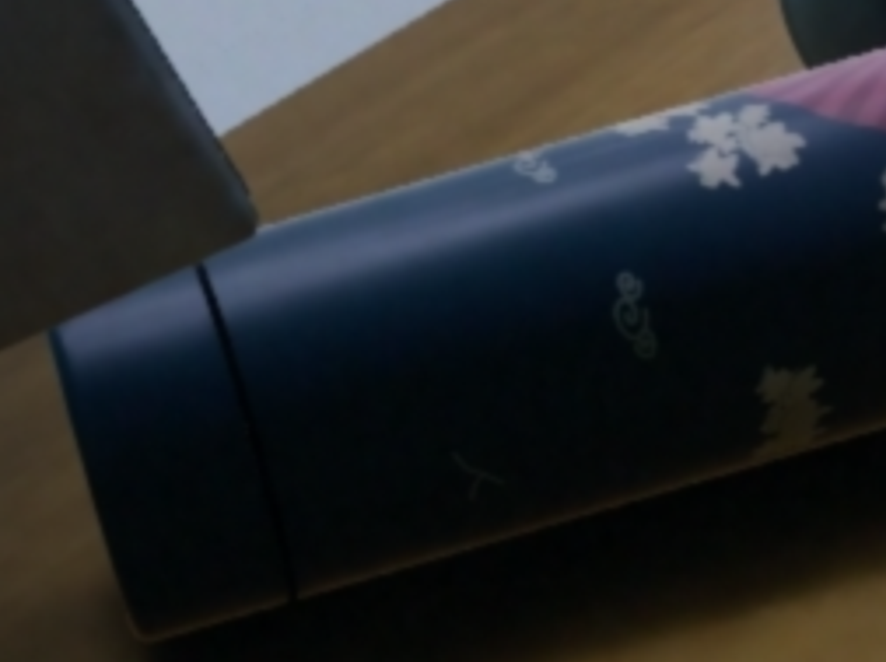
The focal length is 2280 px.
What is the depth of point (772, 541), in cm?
39.4
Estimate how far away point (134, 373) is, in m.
0.379
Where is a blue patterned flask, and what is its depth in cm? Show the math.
Position in the image: (849, 278)
Opposite edges: (717, 98), (818, 447)
Span in pixels = sqrt((818 - 717)**2 + (447 - 98)**2) = 363 px
Actual span ~ 6.3 cm
Depth = focal length * actual span / span in pixels = 2280 * 6.3 / 363 = 39.6 cm
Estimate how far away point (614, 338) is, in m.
0.378
